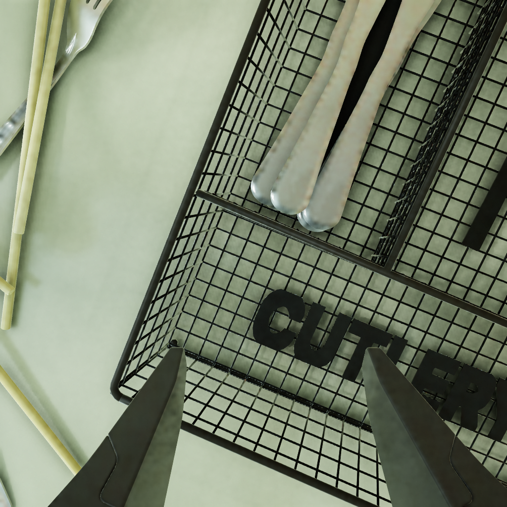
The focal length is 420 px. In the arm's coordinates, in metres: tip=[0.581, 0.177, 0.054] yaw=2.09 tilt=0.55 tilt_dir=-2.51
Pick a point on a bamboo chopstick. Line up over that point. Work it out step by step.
Bamboo chopstick: at (38, 38)
Where the gripper would land: (278, 300)
Error right in the image ≈ -0.119 m
Error up in the image ≈ 0.131 m
Image right, in the arm's axes = (cos(yaw), sin(yaw)) = (cos(2.09), sin(2.09)) = (-0.496, 0.868)
Image up, in the arm's axes = (-sin(yaw), cos(yaw)) = (-0.868, -0.496)
Move = error right × image right + error up × image up = -0.119 × (-0.496, 0.868) + 0.131 × (-0.868, -0.496) = (-0.055, -0.168) m
New position = tip + move = (0.581, 0.177) + (-0.055, -0.168) = (0.526, 0.009) m
Distance to move = √((-0.055)² + (-0.168)²) = 0.177 m
Lined up already (within 0.02 m)? 0.177 ≥ 0.02, so no
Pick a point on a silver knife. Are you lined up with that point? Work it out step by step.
Silver knife: at (302, 172)
Where the gripper would land: (278, 300)
Error right in the image ≈ 0.012 m
Error up in the image ≈ 0.065 m
Image right, in the arm's axes = (cos(yaw), sin(yaw)) = (cos(2.09), sin(2.09)) = (-0.496, 0.868)
Image up, in the arm's axes = (-sin(yaw), cos(yaw)) = (-0.868, -0.496)
Move = error right × image right + error up × image up = 0.012 × (-0.496, 0.868) + 0.065 × (-0.868, -0.496) = (-0.062, -0.022) m
New position = tip + move = (0.581, 0.177) + (-0.062, -0.022) = (0.519, 0.155) m
Distance to move = √((-0.062)² + (-0.022)²) = 0.066 m
Lined up (within 0.02 m)? 0.066 ≥ 0.02, so no
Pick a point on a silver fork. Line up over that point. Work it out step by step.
Silver fork: at (80, 12)
Where the gripper would land: (278, 300)
Error right in the image ≈ -0.097 m
Error up in the image ≈ 0.144 m
Image right, in the arm's axes = (cos(yaw), sin(yaw)) = (cos(2.09), sin(2.09)) = (-0.496, 0.868)
Image up, in the arm's axes = (-sin(yaw), cos(yaw)) = (-0.868, -0.496)
Move = error right × image right + error up × image up = -0.097 × (-0.496, 0.868) + 0.144 × (-0.868, -0.496) = (-0.077, -0.156) m
New position = tip + move = (0.581, 0.177) + (-0.077, -0.156) = (0.504, 0.021) m
Distance to move = √((-0.077)² + (-0.156)²) = 0.174 m
Lined up already (within 0.02 m)? 0.174 ≥ 0.02, so no
